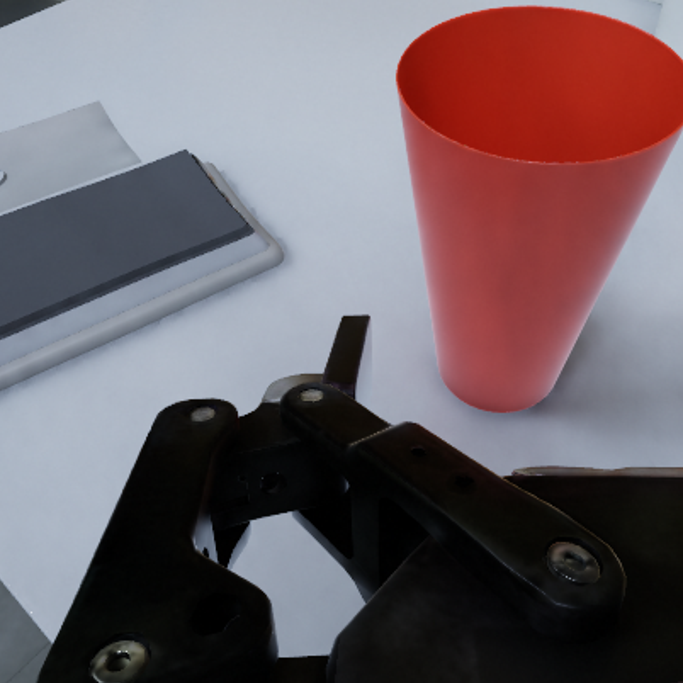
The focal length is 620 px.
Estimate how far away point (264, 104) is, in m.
0.442
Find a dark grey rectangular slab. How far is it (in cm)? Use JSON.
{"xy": [106, 267], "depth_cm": 31.6}
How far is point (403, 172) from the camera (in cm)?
39.4
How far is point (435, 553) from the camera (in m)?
0.083
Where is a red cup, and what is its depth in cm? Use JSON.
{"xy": [515, 145], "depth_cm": 25.0}
